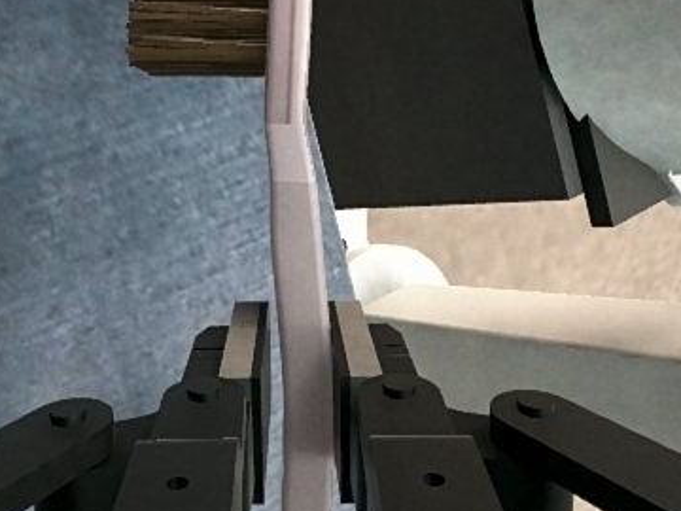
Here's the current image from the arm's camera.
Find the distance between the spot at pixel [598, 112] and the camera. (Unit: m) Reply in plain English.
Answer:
Close to 0.317 meters.
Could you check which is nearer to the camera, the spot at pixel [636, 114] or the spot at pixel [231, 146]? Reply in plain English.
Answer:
The spot at pixel [231, 146] is nearer the lens.
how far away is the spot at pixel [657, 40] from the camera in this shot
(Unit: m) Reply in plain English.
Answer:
Around 0.285 meters.
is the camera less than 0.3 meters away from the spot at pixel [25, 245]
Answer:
Yes
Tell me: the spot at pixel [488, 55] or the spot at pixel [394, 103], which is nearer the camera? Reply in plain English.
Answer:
The spot at pixel [488, 55].
